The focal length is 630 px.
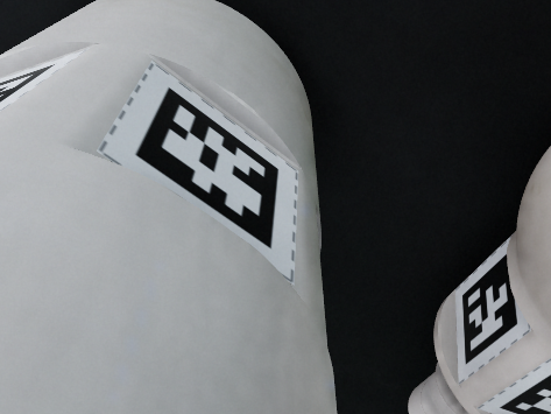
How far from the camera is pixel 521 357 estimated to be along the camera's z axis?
0.411 feet

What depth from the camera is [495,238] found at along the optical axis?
0.524ft

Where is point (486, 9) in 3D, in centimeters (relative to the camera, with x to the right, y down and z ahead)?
(4.2, -3.9, 12.4)

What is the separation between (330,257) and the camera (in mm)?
171

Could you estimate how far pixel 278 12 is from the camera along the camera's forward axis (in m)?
0.130

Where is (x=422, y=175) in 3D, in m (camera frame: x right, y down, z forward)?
(0.035, -0.008, 0.151)

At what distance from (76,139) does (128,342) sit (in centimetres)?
2.6

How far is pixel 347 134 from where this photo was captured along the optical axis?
0.479ft

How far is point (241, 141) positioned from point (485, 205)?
0.086 meters

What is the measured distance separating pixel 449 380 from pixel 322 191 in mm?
54

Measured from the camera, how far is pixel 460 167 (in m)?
0.148

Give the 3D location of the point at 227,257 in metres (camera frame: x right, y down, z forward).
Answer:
(-0.005, 0.005, 0.062)

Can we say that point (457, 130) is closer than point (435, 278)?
Yes

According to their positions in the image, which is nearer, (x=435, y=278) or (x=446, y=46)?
(x=446, y=46)

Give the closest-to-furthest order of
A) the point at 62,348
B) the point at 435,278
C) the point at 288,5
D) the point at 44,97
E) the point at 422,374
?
the point at 62,348 < the point at 44,97 < the point at 288,5 < the point at 435,278 < the point at 422,374

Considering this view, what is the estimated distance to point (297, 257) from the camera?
78mm

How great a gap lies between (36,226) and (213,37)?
0.196 feet

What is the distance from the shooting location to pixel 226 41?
0.342ft

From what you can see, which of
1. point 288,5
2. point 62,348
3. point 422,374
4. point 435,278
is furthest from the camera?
point 422,374

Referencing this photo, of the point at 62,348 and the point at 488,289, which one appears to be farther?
the point at 488,289

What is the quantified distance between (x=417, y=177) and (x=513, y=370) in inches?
1.92

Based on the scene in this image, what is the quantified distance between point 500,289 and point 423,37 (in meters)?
0.057

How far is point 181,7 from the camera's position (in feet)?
0.357
